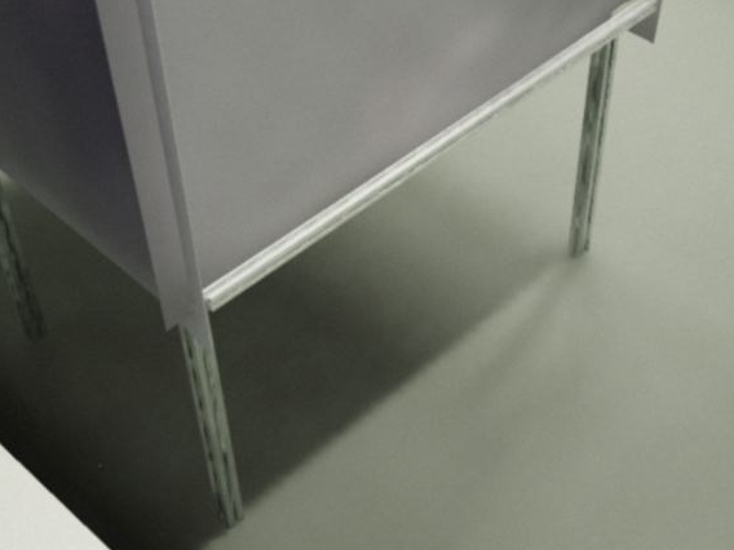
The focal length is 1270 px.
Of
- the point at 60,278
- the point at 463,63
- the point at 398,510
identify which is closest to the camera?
the point at 463,63

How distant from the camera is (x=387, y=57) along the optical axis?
2070 mm

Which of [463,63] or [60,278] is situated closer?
[463,63]

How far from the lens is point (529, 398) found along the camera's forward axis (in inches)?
110.24

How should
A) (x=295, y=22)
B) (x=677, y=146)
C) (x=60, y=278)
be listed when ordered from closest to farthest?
(x=295, y=22)
(x=60, y=278)
(x=677, y=146)

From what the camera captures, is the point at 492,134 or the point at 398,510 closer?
the point at 398,510

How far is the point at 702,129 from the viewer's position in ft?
11.258

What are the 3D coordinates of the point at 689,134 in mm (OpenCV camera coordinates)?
(872, -379, 3418)

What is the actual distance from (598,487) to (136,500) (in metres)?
0.964

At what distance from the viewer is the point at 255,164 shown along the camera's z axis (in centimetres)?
197.1

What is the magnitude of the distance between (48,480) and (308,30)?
1.266 m

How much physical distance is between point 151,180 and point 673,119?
6.645 feet

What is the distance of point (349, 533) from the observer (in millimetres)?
2569

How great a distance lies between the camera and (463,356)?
113.78 inches

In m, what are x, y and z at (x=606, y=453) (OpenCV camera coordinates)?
(0.511, 0.381, 2.688)

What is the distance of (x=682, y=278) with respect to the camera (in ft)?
9.985

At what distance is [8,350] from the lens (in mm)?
2945

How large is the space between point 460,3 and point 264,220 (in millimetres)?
499

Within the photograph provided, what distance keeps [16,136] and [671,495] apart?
4.850 ft

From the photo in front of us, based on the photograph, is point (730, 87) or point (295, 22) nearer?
point (295, 22)

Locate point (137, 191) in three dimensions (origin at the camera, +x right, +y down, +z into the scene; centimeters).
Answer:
(-32.7, -11.9, 181.6)

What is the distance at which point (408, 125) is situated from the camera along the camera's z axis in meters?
2.215

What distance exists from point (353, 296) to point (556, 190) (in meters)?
0.637
